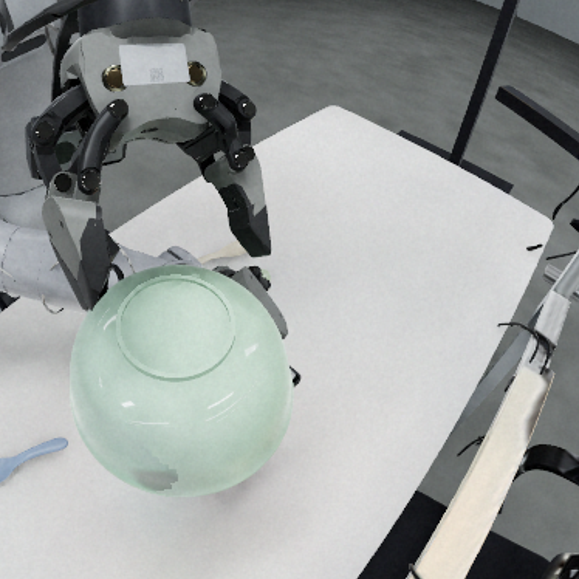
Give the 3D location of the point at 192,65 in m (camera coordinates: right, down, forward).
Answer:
(-0.048, -0.104, 0.194)

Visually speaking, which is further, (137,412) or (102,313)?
(102,313)

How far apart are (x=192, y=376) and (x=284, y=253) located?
25.93 inches

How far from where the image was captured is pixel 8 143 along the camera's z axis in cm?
59.3

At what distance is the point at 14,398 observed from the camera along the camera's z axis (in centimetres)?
62.3

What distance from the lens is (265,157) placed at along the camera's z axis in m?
1.074

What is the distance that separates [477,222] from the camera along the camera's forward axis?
98.5cm

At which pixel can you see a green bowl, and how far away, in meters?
(191, 364), 0.225 meters

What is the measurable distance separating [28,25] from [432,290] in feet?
2.638

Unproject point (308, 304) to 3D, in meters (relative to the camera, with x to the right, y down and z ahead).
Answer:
(0.034, 0.026, 0.793)

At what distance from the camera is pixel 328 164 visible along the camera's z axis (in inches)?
42.29

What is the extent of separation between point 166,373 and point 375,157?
1016mm

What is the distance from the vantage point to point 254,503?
1.855 ft

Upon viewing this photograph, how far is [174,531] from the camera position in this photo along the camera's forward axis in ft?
1.740

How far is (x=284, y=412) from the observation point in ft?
0.888

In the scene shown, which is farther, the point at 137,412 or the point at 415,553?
the point at 415,553

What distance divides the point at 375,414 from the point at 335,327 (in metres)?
0.169

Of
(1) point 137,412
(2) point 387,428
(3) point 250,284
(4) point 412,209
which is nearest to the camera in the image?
(1) point 137,412
